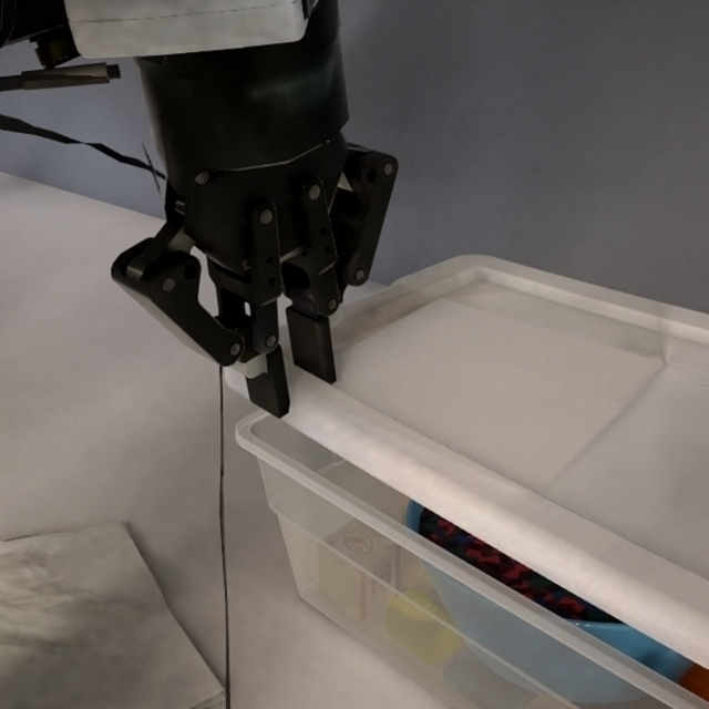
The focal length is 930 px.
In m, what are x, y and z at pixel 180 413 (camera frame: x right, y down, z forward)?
(-0.134, 0.046, 0.712)

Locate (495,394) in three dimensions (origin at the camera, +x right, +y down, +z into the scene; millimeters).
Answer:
(65, 19, 424)

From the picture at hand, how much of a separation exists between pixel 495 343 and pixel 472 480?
0.402 feet

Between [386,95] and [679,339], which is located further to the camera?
[386,95]

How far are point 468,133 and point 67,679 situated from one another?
53.5cm

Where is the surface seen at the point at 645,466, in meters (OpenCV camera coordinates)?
(0.117, 0.045, 0.373)

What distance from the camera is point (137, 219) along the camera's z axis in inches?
43.23

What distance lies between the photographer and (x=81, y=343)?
2.684 ft

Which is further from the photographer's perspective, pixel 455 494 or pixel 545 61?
pixel 545 61

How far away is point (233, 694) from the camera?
0.472 metres

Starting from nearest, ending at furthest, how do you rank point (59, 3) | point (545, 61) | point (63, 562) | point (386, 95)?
point (59, 3) < point (63, 562) < point (545, 61) < point (386, 95)

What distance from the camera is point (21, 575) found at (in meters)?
0.541

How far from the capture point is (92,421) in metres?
0.705

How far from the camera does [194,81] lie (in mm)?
306

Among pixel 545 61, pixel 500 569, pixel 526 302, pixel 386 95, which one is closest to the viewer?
pixel 500 569

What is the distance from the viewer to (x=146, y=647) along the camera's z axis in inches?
19.50

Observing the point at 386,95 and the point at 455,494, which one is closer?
the point at 455,494

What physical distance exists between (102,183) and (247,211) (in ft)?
2.798

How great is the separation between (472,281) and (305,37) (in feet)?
0.834

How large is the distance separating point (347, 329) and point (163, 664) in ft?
0.655

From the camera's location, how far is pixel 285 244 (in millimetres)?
373

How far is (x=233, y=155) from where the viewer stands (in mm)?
320

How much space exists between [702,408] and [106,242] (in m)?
0.777
